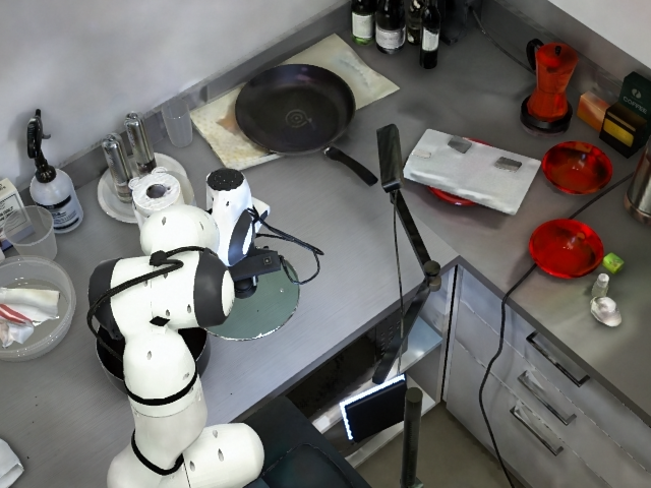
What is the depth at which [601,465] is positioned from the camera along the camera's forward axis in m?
2.497

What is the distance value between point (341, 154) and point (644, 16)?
0.816 m

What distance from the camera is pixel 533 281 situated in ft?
7.820

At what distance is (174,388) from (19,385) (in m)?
0.915

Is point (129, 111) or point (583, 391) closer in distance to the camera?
point (583, 391)

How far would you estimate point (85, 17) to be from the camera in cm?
229.4

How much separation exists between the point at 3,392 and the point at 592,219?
1431 mm

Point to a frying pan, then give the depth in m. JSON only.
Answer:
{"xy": [299, 122], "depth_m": 2.701}

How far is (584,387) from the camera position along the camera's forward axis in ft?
7.726

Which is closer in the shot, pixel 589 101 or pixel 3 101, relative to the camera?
pixel 3 101

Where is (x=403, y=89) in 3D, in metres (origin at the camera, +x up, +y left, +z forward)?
(0.416, -0.210, 2.766)

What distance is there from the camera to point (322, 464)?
2.092 metres

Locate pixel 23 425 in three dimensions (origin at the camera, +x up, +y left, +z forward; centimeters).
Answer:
(-39.3, 65.3, 221.3)

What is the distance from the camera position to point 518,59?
281.7 centimetres

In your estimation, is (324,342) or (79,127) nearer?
(324,342)

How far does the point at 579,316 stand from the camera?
7.617 ft

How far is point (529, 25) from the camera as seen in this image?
9.026ft

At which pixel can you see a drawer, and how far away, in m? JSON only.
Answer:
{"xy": [548, 394], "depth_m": 2.519}

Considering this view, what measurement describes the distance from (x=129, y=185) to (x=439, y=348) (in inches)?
37.93
